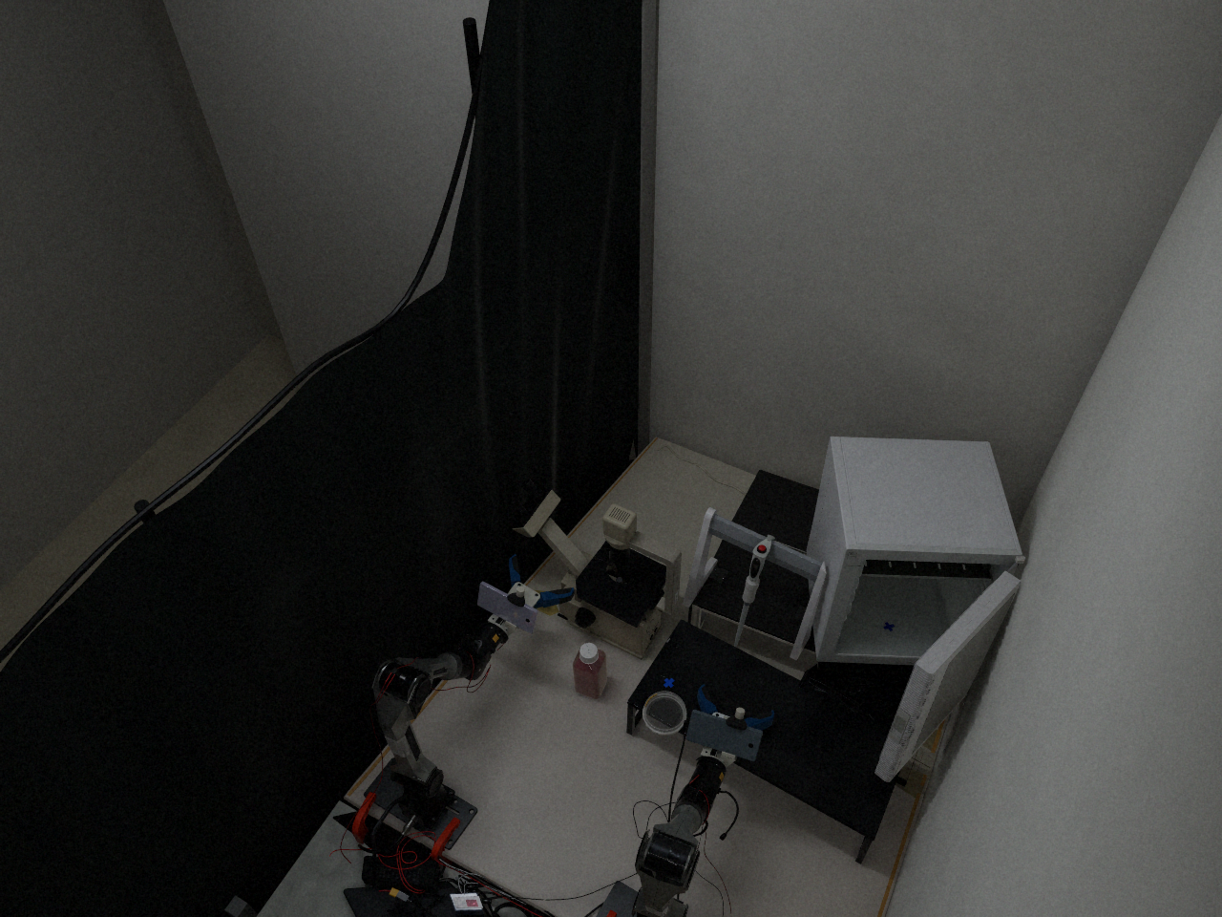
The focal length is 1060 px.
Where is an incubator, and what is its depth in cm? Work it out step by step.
Position in the image: (881, 519)
Opposite edges: (909, 759), (919, 439)
Apparent size = √((919 - 909)² + (759 - 439)²) = 320 px
Physical size ≈ 64.0 cm
Distance = focal length · physical size / apparent size = 1060 · 64.0 / 320 = 212.0 cm
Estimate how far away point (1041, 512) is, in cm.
209.4
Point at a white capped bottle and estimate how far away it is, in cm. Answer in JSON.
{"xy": [594, 677], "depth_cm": 235.2}
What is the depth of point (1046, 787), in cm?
104.0
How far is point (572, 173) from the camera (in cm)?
212.0
